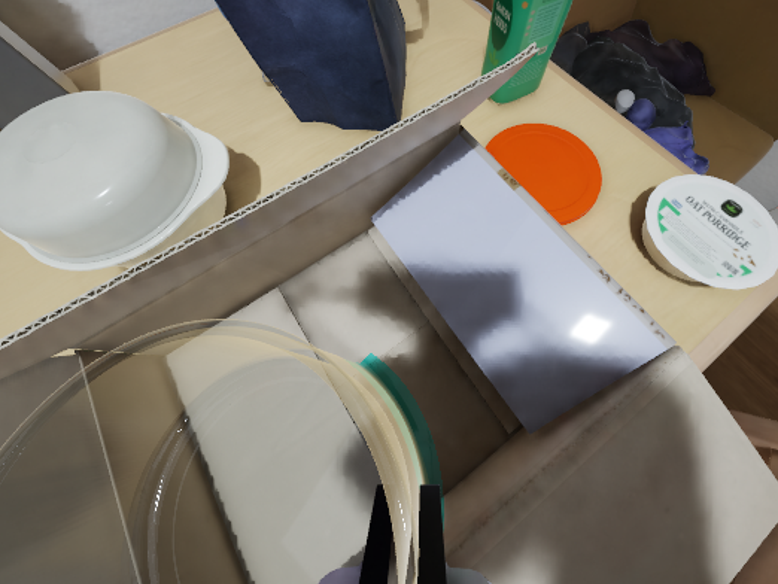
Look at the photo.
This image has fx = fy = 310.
Input: tool tip to the white lidded dish @ (52, 179), in tool frame
Output: left by 309mm; up by 149mm; forward by 158mm
